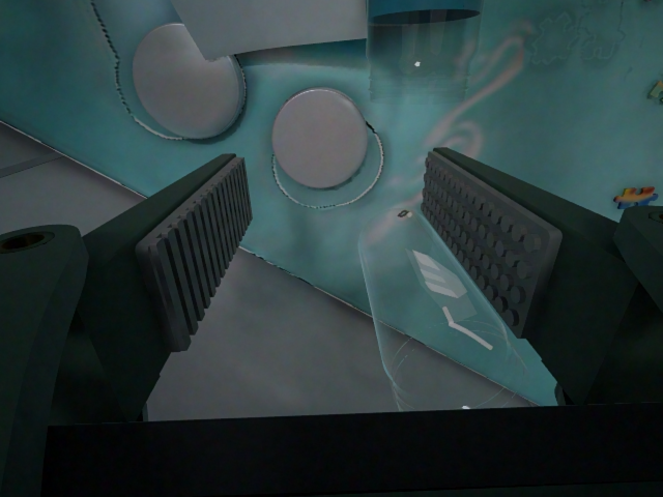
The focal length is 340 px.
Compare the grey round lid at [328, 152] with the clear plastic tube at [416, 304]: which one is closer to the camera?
The clear plastic tube is the nearer one.
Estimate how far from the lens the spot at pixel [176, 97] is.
The depth is 16.9 cm.
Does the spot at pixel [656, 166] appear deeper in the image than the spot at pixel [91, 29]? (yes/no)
yes
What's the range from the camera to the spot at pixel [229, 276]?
It's 19.5 cm away.
